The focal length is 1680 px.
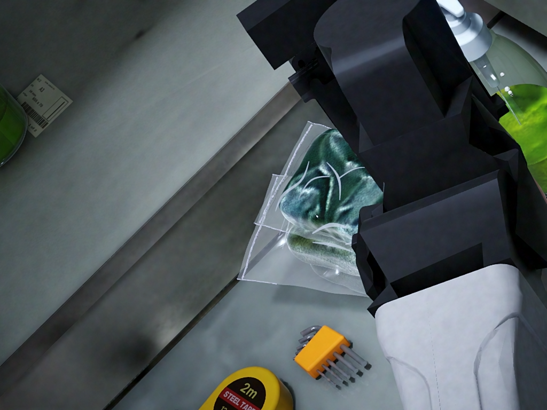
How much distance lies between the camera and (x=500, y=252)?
696mm

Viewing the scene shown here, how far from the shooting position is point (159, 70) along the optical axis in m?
1.234

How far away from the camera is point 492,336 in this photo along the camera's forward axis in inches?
26.57

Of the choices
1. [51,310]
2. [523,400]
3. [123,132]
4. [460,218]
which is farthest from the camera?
[123,132]

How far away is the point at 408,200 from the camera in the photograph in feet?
2.523

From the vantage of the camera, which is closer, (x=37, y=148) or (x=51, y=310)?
(x=51, y=310)

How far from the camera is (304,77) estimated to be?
86.3 cm

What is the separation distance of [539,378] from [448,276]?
0.192ft

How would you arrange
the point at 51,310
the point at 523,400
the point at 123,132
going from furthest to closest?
the point at 123,132 > the point at 51,310 > the point at 523,400

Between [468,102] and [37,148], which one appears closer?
[468,102]

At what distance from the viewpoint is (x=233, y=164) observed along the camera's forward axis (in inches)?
45.38

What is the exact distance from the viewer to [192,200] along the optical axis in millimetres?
1146

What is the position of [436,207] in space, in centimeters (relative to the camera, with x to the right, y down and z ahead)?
(7.1, 0.1, 72.9)

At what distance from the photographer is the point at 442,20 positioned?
756 millimetres

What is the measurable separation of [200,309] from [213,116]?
0.150 meters

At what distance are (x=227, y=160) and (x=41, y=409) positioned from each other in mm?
222

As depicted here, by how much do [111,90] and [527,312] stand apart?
0.616 meters

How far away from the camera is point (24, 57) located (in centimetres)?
133.8

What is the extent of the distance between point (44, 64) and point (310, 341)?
13.41 inches

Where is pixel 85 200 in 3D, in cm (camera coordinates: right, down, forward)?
(-13.2, -0.3, 118.2)

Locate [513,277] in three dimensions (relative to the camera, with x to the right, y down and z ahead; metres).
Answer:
(0.098, 0.030, 0.691)

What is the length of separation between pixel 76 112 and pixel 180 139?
0.120 meters
